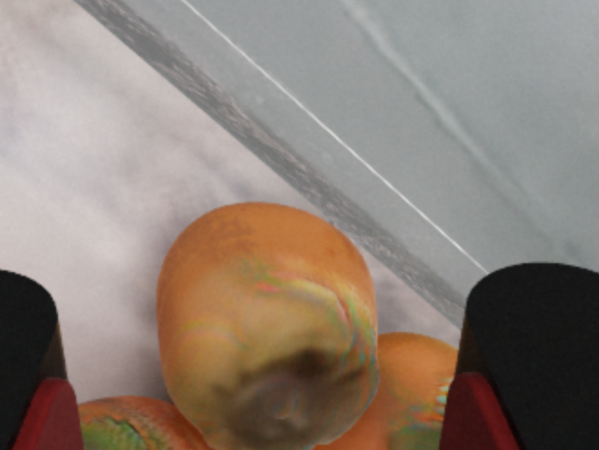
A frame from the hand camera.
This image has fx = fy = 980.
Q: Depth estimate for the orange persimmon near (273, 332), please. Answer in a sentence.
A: Looking through the camera, the orange persimmon near (273, 332) is about 16.2 cm away.
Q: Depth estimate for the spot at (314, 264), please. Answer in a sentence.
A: Looking through the camera, the spot at (314, 264) is about 17.1 cm away.
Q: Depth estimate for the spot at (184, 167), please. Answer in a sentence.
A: Looking through the camera, the spot at (184, 167) is about 19.7 cm away.
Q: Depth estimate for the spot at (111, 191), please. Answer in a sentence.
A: Looking through the camera, the spot at (111, 191) is about 19.5 cm away.
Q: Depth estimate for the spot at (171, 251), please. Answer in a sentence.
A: Looking through the camera, the spot at (171, 251) is about 18.5 cm away.
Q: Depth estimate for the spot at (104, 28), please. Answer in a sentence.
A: Looking through the camera, the spot at (104, 28) is about 18.1 cm away.
